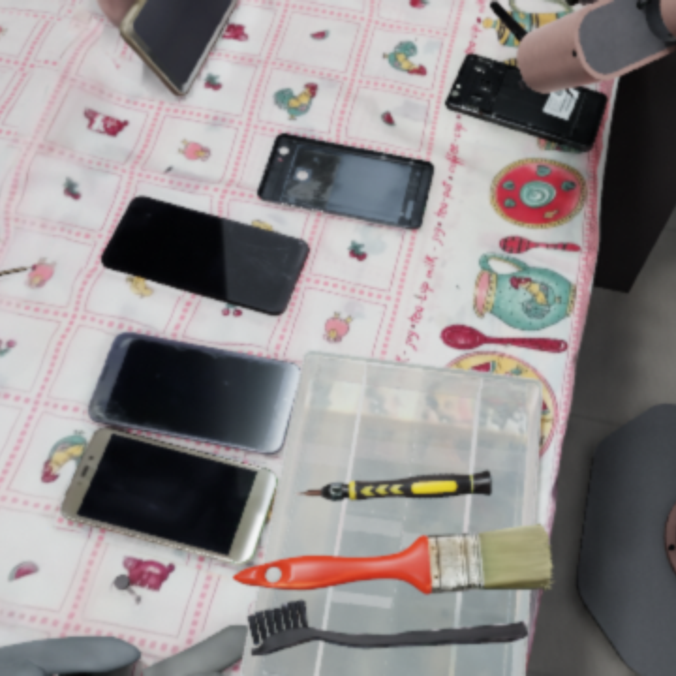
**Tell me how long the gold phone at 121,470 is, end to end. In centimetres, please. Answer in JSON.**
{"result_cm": 15.0}

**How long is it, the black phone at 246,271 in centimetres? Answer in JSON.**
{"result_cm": 16.5}

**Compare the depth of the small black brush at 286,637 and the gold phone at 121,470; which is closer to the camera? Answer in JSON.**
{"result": "small black brush"}

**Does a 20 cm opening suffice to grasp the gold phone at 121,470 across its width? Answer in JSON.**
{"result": true}

